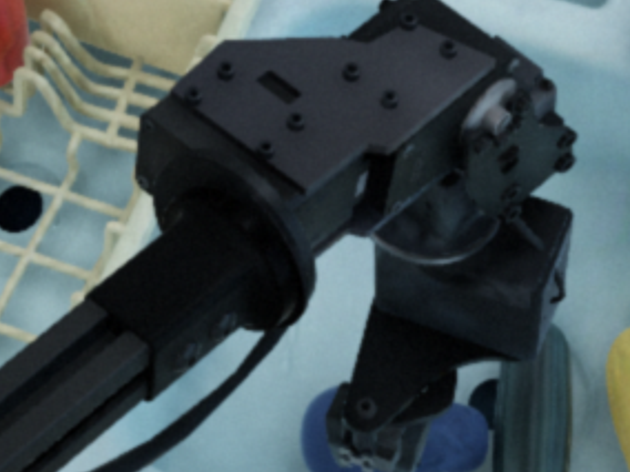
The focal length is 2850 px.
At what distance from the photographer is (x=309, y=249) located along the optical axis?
0.671 meters

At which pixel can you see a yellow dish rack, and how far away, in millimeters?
[156, 18], 928 millimeters

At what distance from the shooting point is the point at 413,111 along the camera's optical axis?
2.276ft

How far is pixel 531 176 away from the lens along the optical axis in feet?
2.491

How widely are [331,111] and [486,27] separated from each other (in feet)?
0.752

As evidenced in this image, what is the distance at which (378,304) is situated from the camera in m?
0.810

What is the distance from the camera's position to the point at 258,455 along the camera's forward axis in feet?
2.985

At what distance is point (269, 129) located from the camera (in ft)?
2.251

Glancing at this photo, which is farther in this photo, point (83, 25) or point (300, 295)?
point (83, 25)

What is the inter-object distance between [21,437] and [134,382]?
0.134ft

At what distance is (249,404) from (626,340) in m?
0.123

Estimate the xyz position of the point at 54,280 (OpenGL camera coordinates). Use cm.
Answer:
(-8.6, -1.5, -93.8)

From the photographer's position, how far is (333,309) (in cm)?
92.9

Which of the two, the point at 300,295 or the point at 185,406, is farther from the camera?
the point at 185,406

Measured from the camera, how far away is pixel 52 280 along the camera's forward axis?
0.938m

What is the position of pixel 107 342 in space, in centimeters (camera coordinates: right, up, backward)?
(-4.8, -2.5, -66.1)

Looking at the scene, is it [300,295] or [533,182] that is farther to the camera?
[533,182]

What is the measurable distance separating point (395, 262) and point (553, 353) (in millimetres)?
134
